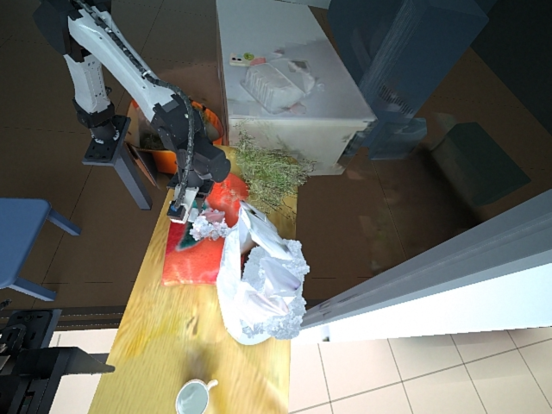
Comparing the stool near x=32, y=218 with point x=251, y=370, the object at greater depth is the stool near x=32, y=218.
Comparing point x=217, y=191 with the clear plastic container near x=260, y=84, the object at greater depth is the clear plastic container near x=260, y=84.
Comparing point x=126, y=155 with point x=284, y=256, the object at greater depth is point x=126, y=155.
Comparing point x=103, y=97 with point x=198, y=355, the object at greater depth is point x=103, y=97.
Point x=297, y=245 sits sixty centimetres from the camera.
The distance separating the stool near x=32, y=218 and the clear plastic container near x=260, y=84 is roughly ninety-two centimetres.
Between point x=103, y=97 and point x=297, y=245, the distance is sixty-two centimetres.
